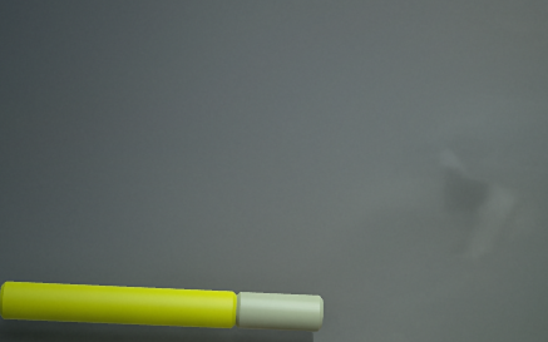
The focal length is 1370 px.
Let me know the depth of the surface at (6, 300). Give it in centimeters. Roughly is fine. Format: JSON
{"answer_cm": 54}
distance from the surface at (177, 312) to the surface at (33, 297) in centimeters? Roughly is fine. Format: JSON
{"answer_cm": 6}
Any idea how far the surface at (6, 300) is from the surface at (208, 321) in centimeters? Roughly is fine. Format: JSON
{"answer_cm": 8}
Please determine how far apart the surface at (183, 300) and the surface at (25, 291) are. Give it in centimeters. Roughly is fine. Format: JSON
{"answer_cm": 6}
